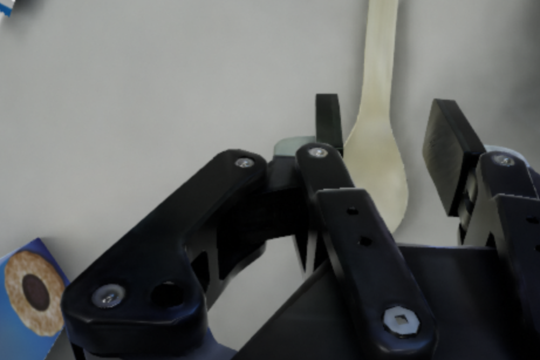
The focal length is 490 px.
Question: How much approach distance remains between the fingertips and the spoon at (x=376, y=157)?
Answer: 3.6 cm

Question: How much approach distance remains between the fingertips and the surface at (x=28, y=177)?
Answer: 3.4 cm

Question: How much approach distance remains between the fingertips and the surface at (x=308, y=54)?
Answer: 5.6 cm

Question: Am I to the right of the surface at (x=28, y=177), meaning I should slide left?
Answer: yes

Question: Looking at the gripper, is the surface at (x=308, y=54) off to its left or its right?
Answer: left

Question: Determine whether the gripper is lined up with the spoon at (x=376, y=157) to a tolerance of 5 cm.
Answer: yes

